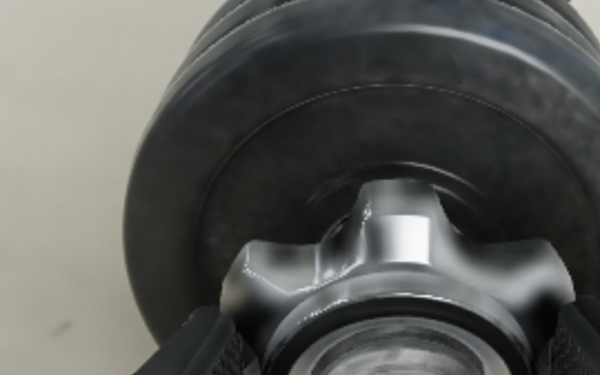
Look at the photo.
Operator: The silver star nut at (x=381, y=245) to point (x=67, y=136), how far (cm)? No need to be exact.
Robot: 16cm
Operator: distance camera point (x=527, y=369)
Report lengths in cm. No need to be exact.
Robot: About 11cm.
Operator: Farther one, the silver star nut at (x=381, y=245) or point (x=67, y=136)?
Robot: Point (x=67, y=136) lies farther out.
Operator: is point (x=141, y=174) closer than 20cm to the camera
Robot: Yes.
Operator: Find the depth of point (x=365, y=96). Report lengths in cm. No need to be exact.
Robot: It's about 13cm away.
